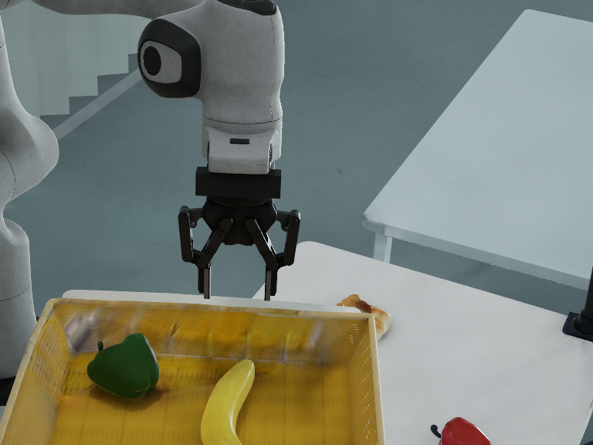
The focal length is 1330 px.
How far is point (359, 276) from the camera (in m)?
2.374
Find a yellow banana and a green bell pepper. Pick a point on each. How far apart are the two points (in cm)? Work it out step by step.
Yellow banana: pixel (235, 383), depth ~ 149.9 cm
Green bell pepper: pixel (113, 365), depth ~ 148.9 cm
Difference in the image plane ~ 13.8 cm
Depth difference = 149.9 - 148.9 = 1.0 cm
Straight-line distance = sqrt(difference in the image plane**2 + depth difference**2) = sqrt(13.8**2 + 1.0**2) = 13.8 cm
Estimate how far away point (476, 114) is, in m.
2.947
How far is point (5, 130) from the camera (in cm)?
189.6
